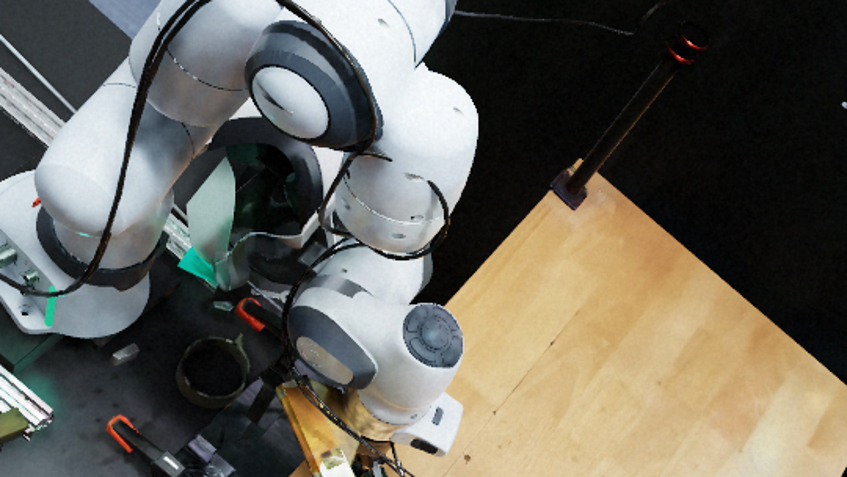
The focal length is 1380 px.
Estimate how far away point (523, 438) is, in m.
1.799
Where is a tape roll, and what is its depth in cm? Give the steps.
Location: (181, 377)
Opposite edges: (175, 378), (249, 366)
Span in pixels = √((249 - 175)² + (378 - 366)²) = 75 px
Actual span ≈ 8.7 cm
Depth = focal length · actual span / span in pixels = 1380 · 8.7 / 75 = 160.1 cm
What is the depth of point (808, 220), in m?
1.992
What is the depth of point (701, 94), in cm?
194.6
